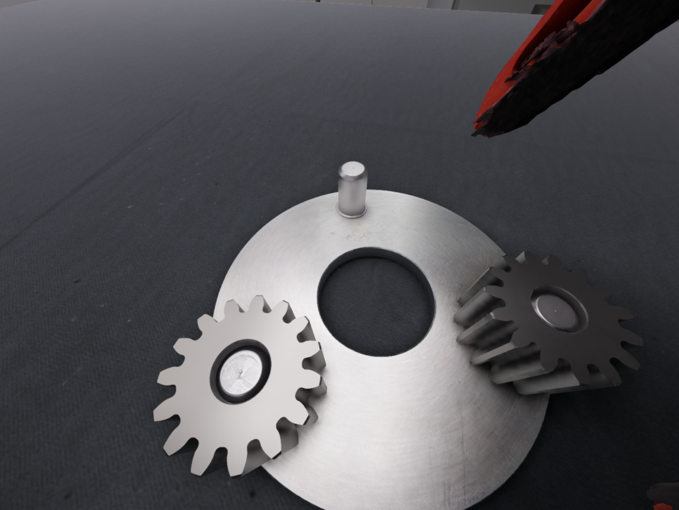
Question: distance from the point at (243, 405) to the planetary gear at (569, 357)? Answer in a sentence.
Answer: The point at (243, 405) and the planetary gear at (569, 357) sit about 3.4 inches from each other.

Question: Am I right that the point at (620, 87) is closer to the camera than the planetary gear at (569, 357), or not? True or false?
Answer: False

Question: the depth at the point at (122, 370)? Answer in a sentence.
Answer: The point at (122, 370) appears at a camera distance of 3.7 inches.

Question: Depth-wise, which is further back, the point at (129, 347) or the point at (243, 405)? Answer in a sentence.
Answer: Between the point at (243, 405) and the point at (129, 347), the one that lies farther from the camera is the point at (129, 347).

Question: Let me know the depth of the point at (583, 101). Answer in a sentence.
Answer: Along the camera's viewing axis, the point at (583, 101) is 8.8 inches out.

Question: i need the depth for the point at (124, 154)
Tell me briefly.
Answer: The point at (124, 154) is at a depth of 7.0 inches.

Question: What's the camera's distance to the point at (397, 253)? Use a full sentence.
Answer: The distance between the camera and the point at (397, 253) comes out to 4.5 inches.

